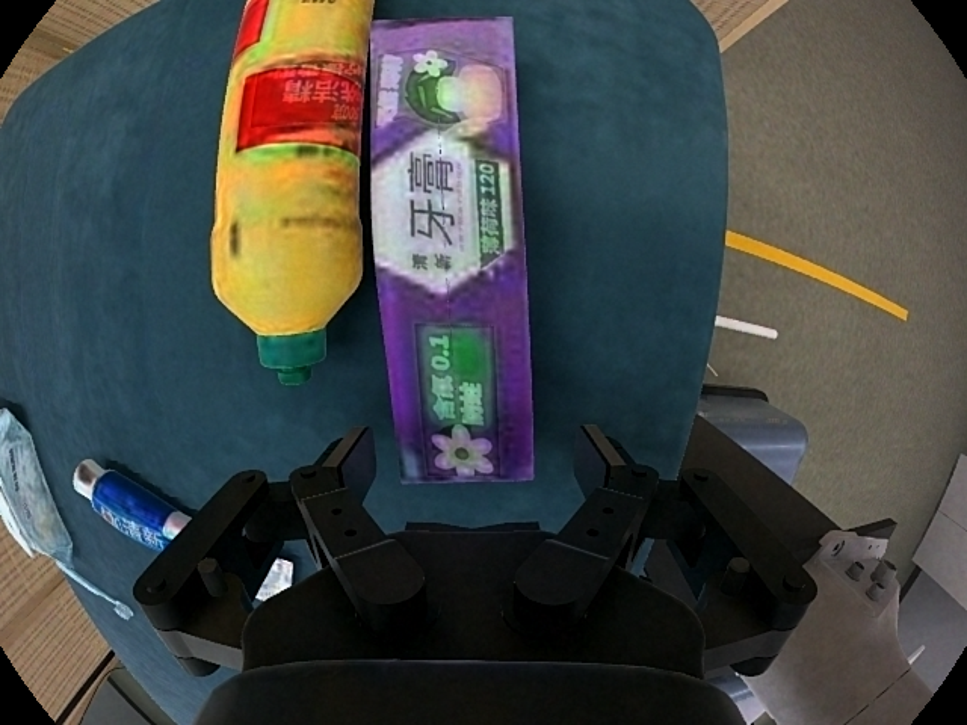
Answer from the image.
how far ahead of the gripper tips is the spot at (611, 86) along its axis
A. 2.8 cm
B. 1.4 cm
A
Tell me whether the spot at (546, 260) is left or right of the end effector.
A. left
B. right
B
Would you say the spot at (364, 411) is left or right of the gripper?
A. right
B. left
B
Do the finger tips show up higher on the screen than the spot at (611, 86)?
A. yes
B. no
B
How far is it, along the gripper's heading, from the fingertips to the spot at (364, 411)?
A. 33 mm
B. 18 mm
A
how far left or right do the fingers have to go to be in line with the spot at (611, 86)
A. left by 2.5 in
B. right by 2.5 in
B
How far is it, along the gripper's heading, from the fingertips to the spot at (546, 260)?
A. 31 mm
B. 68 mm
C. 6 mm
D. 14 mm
A
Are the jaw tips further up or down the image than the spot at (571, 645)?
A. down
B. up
B
